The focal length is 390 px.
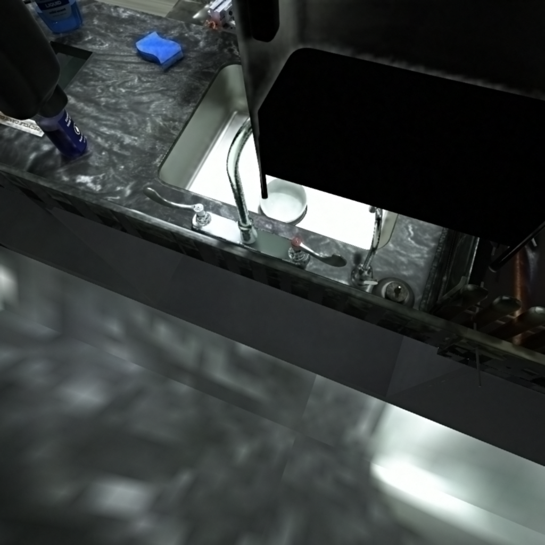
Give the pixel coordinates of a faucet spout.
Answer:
(246, 131)

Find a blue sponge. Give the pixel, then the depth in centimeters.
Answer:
(145, 47), 100.0 centimeters

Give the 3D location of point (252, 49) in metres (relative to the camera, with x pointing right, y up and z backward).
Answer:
(-0.020, 0.221, -0.389)

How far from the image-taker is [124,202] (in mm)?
852

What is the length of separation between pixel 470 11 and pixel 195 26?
2.871ft

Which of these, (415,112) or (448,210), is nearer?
(448,210)

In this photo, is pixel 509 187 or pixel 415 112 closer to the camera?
pixel 509 187

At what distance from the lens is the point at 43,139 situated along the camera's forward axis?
3.058ft

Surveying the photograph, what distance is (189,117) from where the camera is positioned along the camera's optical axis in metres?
0.933

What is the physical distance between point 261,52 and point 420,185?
0.706ft

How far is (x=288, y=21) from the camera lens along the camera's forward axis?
1.460ft

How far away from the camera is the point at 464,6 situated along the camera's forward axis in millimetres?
378

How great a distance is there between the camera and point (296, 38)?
470mm

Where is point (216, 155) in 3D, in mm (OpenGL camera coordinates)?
(-150, 317, -1062)

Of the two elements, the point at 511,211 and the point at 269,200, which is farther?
the point at 269,200

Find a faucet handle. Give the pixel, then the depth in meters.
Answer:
(336, 262), 0.677 meters

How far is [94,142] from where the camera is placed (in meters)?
0.919

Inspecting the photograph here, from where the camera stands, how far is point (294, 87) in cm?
45.5

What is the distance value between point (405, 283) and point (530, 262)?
0.243 meters

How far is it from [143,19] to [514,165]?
3.509 feet
